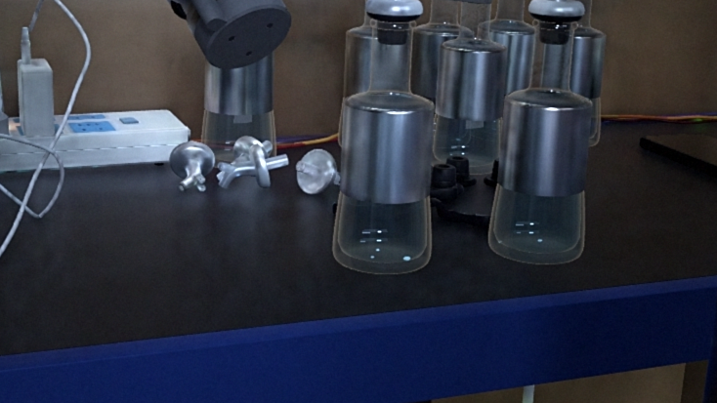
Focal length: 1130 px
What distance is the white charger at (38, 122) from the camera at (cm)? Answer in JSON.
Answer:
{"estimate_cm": 87.0}
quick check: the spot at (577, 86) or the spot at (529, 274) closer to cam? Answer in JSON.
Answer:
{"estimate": "spot at (529, 274)"}
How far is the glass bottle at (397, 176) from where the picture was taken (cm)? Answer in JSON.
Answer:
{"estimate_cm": 68.1}
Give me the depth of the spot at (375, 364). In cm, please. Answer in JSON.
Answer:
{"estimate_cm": 62.5}
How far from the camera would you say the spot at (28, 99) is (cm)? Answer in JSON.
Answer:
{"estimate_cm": 86.2}
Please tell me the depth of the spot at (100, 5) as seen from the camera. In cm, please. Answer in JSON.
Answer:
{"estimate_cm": 94.1}
